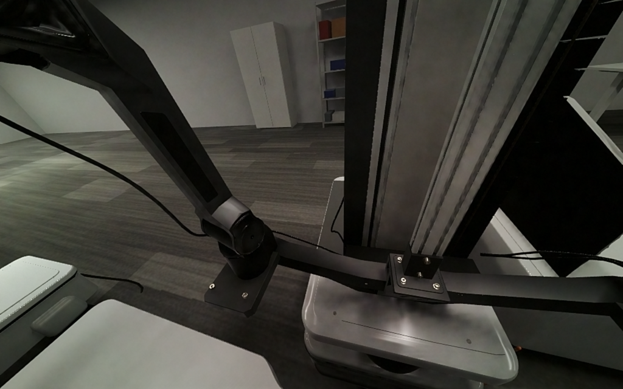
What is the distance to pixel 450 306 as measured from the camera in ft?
1.456

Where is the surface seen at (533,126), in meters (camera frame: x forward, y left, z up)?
(0.244, -0.299, 0.092)

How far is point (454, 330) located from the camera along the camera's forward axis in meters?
0.405

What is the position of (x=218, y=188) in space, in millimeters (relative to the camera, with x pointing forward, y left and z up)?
(249, 127, 9)

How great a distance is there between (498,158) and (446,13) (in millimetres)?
216

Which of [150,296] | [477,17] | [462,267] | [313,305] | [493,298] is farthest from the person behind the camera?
[150,296]

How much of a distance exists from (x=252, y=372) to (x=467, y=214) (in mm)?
454

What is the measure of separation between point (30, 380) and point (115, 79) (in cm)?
51.5

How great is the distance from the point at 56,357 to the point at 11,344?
109.2 cm

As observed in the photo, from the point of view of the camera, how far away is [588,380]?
70.1cm

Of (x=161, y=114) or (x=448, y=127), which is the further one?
(x=448, y=127)

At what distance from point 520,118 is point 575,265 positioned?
615 mm

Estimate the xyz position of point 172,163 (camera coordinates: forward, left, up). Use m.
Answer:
(0.197, 0.151, 0.033)

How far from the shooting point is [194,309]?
108.7cm

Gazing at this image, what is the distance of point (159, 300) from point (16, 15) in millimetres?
1546

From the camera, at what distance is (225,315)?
3.412 feet

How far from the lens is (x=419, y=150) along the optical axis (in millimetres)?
279

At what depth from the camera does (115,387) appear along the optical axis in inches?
10.82

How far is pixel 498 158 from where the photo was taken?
27.8 cm

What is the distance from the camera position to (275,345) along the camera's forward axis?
901 mm

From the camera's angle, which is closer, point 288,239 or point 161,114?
point 161,114

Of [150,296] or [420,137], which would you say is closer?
[420,137]

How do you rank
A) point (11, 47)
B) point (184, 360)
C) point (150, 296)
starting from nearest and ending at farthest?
point (11, 47) < point (184, 360) < point (150, 296)
